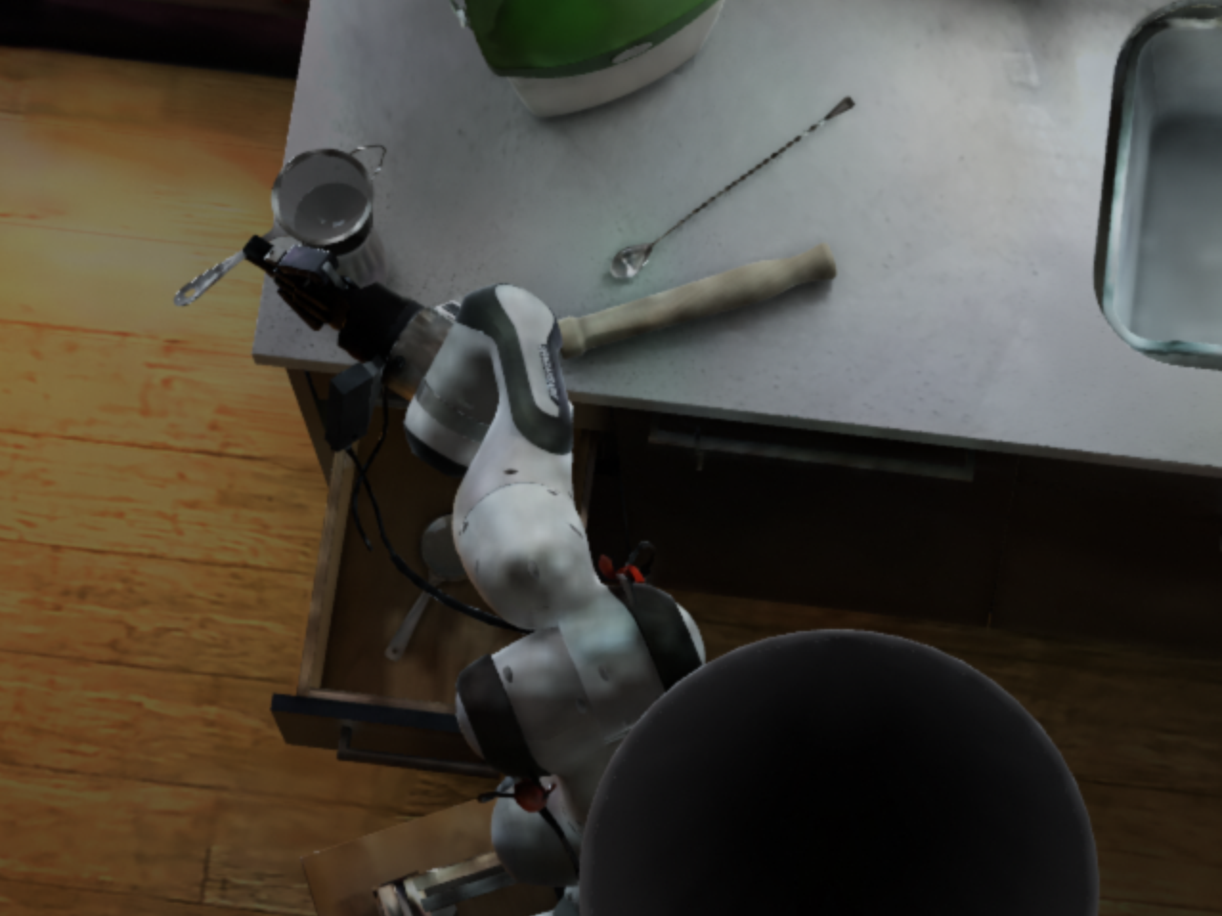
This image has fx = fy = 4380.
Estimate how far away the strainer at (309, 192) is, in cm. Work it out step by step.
Physical span ≈ 10.0 cm
Opposite edges: (271, 191), (374, 196)
Apparent span = √((374 - 271)² + (196 - 191)²) = 103 px
Depth = focal length × physical span / apparent span = 4380 × 10.0 / 103 = 425.2 cm
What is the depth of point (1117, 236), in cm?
443.8
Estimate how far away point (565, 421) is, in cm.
388.6
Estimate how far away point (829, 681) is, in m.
2.699
